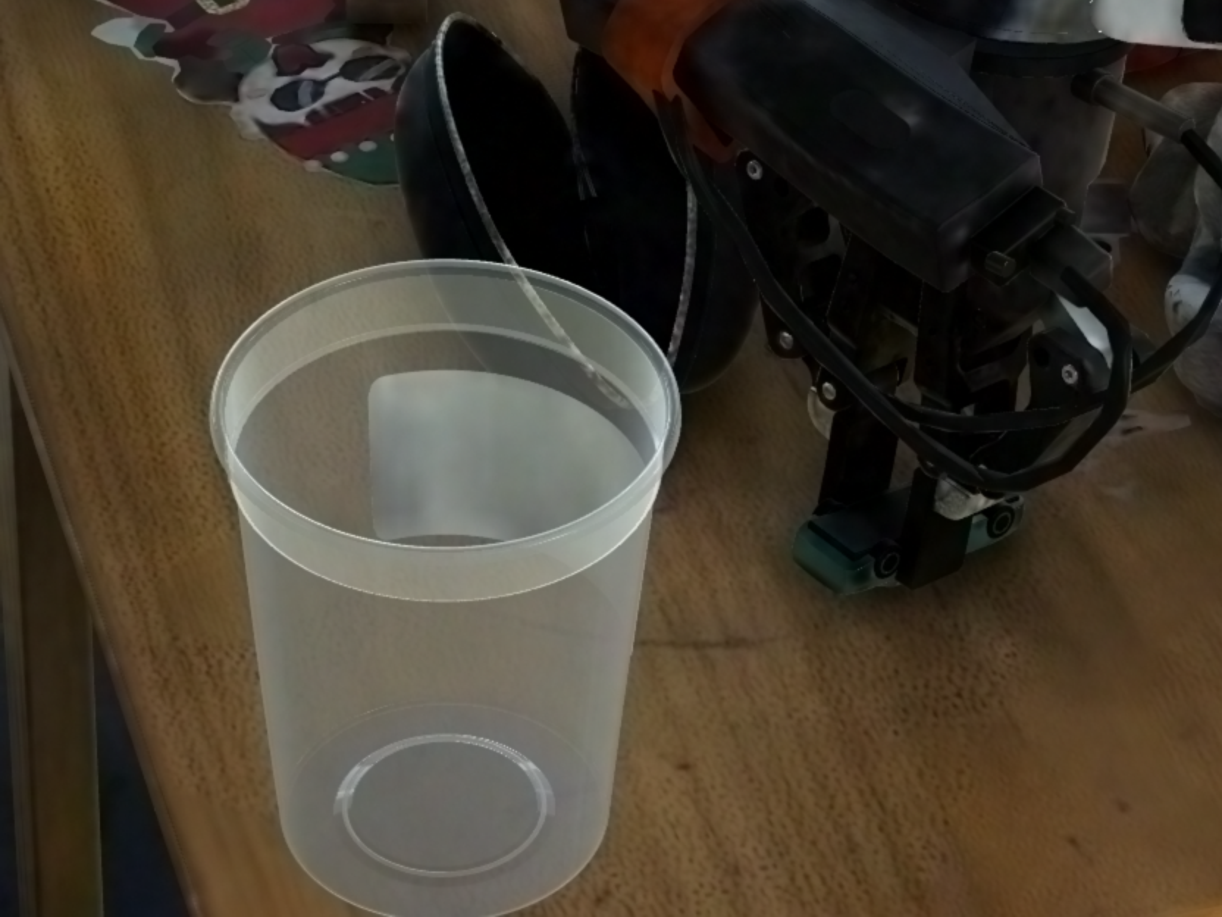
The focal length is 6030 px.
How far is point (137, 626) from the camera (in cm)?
162.4
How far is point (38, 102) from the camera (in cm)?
180.8
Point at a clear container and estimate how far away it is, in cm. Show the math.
Location: (460, 645)
Edges: (248, 587), (641, 587)
Apparent size = 641 − 248 = 393 px
Actual size ≈ 9.7 cm
Distance = focal length × actual size / apparent size = 6030 × 9.7 / 393 = 148.8 cm
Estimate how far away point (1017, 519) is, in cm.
165.6
